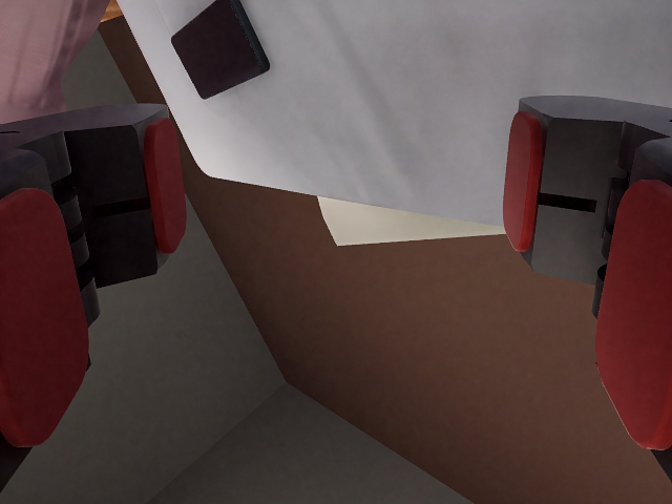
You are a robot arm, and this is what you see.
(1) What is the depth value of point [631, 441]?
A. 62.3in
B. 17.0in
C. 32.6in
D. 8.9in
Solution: A. 62.3in
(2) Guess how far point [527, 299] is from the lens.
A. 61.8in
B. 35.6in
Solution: A. 61.8in
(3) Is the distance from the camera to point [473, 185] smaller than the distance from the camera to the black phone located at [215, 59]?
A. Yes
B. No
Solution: A. Yes
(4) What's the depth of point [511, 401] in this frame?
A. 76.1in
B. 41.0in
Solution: A. 76.1in
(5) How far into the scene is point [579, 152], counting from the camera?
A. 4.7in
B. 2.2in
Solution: A. 4.7in
